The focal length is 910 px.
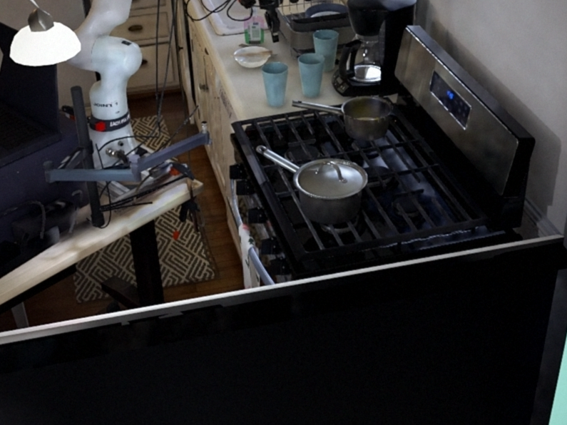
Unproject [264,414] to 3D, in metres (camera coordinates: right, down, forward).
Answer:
(-0.050, 0.543, 2.435)

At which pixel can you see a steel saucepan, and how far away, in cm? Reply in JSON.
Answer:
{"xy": [356, 108], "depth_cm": 282.3}

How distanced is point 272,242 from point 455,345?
1.863ft

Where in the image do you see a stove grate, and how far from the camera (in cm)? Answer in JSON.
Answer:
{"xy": [267, 191], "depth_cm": 254.5}

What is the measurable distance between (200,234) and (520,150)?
1.972 metres

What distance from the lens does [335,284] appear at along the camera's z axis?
7.350 ft

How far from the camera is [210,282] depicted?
3.713 meters

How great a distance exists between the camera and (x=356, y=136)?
274.4 cm

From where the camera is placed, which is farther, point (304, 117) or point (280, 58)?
point (280, 58)

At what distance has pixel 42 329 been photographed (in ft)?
6.870

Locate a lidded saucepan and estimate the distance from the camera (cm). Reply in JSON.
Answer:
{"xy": [332, 214], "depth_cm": 237.1}

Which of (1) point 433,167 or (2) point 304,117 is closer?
(1) point 433,167

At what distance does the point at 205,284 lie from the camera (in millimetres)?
3703

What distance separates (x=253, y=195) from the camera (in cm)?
272.5

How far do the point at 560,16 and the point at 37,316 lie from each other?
7.574 ft

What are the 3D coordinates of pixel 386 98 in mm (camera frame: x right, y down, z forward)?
(336, -373, 2970)

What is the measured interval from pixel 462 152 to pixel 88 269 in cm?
187.1

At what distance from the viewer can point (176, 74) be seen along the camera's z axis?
4977 millimetres

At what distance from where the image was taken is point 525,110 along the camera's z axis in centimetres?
243.6

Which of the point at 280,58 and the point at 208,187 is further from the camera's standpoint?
the point at 208,187
